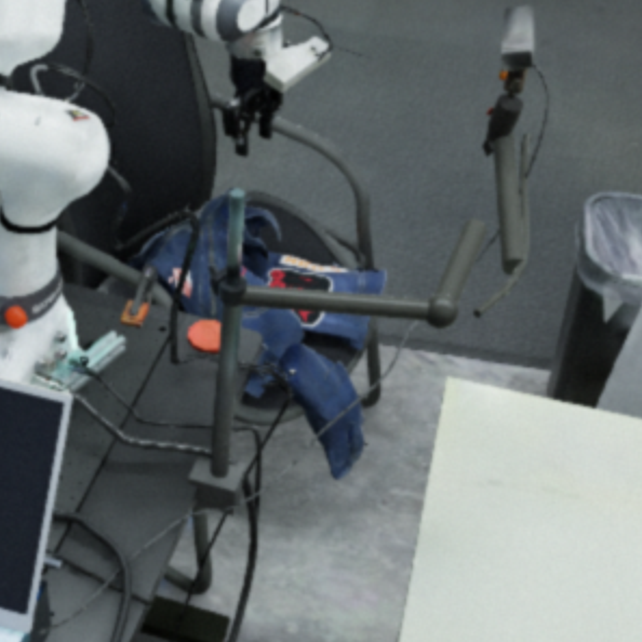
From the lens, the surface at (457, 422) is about 1.6 meters away.
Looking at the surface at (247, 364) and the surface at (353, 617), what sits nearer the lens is the surface at (247, 364).
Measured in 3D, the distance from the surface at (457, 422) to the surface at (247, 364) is 0.3 meters.
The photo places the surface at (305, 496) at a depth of 2.4 meters.
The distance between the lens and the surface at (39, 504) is 1.1 meters.
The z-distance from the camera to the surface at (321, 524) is 2.4 meters.
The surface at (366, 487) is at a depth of 2.5 meters.
